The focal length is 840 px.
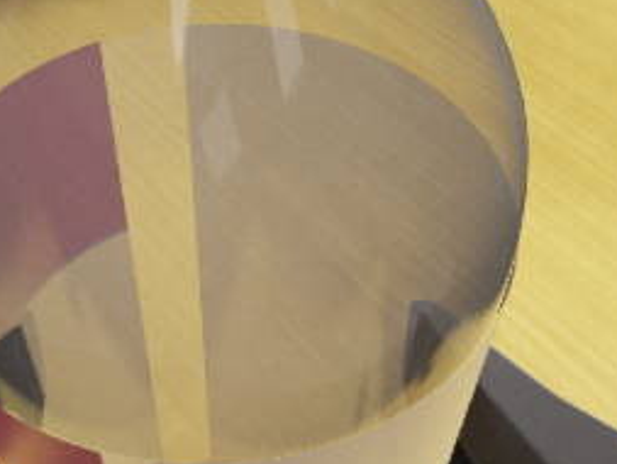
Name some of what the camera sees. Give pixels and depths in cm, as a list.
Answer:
- clear bottle [154, 362]: 5.3 cm

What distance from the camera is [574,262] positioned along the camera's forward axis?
0.26m

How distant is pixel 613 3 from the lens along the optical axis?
361 millimetres

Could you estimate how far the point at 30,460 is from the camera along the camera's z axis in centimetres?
6.6

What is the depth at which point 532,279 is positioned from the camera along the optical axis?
25.4 centimetres

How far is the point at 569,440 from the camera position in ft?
0.25
